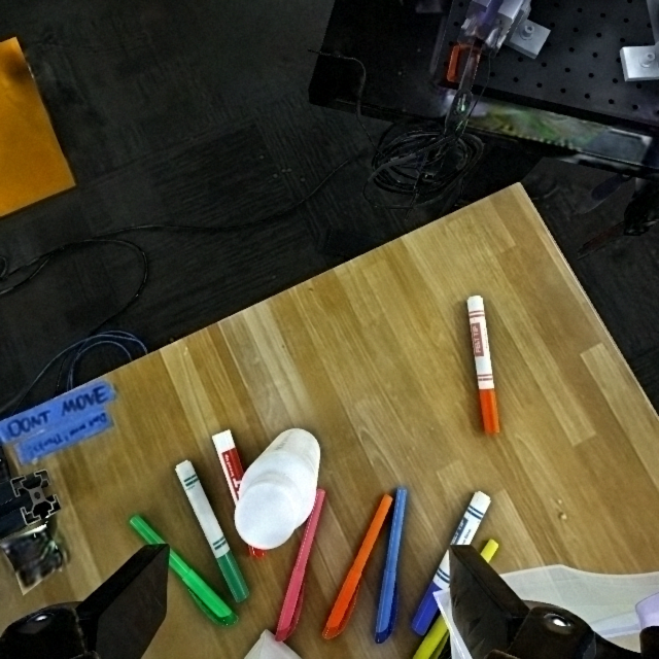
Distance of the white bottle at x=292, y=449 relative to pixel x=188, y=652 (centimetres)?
25.6
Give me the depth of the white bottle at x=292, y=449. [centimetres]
26.7
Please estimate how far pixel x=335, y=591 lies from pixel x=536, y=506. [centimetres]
21.3
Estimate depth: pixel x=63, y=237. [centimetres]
120.6
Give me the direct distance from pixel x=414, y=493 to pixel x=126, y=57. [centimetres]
163.8
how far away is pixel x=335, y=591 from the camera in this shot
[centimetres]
35.9
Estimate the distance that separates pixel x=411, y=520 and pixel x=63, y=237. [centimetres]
134.4
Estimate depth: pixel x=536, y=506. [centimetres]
36.9
